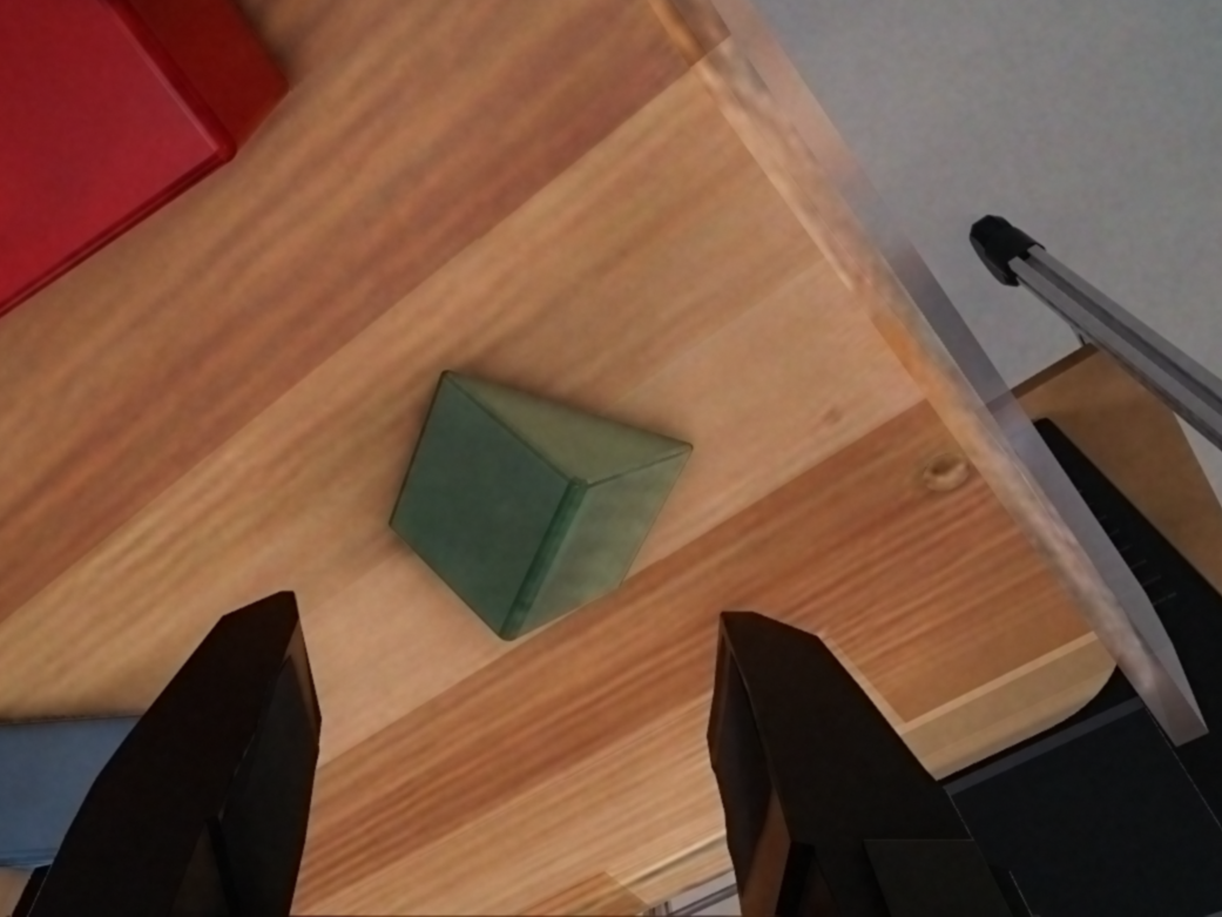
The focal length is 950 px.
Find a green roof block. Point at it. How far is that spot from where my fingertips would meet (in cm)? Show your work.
Where the fingertips would meet: pixel (520, 673), depth ≈ 12.6 cm
Green roof block: pixel (515, 489), depth ≈ 12.7 cm
Ahead = object depth − fingertip depth = 12.7 − 12.6 = 0.1 cm
Right of the fingertips ≈ -0.1 cm
Down from the fingertips ≈ -2.4 cm
Total distance = √(ahead² + right² + down²) = √(0.1² + (-0.1)² + (-2.4)²) = 2.4 cm
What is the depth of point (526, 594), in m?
0.130
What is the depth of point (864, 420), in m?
0.140
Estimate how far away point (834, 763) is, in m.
0.096
